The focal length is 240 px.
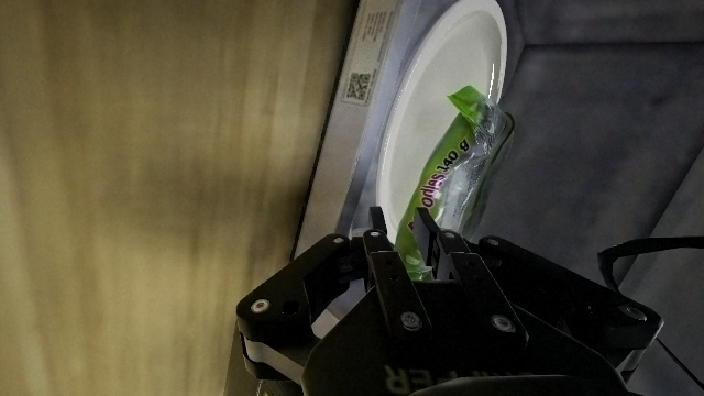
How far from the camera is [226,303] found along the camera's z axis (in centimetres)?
18.3

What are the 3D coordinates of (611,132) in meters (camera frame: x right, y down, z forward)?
(0.284, -0.072, 0.268)

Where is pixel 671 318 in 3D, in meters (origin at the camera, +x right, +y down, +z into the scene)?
(0.211, 0.079, 0.161)

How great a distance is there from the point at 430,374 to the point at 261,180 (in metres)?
0.15

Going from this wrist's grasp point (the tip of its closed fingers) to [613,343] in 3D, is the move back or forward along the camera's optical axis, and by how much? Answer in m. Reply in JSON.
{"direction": "back", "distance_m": 0.096}

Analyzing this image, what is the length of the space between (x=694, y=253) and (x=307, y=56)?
0.30 meters

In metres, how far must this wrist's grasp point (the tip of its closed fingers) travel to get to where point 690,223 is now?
0.23

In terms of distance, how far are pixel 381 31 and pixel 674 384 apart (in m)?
0.25

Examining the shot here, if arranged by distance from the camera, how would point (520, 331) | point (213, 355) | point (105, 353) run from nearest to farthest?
point (520, 331) < point (105, 353) < point (213, 355)

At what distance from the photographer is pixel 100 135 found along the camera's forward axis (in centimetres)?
10.4

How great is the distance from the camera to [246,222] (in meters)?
0.17

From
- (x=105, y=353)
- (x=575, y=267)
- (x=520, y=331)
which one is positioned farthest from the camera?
(x=575, y=267)

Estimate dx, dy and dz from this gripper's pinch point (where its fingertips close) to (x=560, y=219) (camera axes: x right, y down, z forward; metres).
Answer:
(0.219, 0.010, 0.124)

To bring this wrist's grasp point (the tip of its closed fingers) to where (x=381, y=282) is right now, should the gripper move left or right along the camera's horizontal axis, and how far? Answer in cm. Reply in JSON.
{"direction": "left", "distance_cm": 2.1}

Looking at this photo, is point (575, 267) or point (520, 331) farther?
point (575, 267)

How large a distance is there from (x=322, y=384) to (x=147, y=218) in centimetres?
12.5

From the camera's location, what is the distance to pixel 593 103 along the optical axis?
0.28 meters

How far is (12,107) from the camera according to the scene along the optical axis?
86 mm

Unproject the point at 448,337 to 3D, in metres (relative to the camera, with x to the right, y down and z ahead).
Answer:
(0.028, 0.040, 0.070)

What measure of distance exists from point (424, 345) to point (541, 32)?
0.36 meters

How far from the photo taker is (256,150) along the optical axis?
15.7cm

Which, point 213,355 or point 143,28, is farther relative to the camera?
point 213,355

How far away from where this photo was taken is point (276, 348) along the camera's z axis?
7.4 cm

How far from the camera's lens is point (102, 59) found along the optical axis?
0.318 ft

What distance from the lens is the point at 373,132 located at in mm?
151

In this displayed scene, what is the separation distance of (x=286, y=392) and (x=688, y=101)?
0.41 metres

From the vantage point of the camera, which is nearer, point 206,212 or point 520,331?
point 520,331
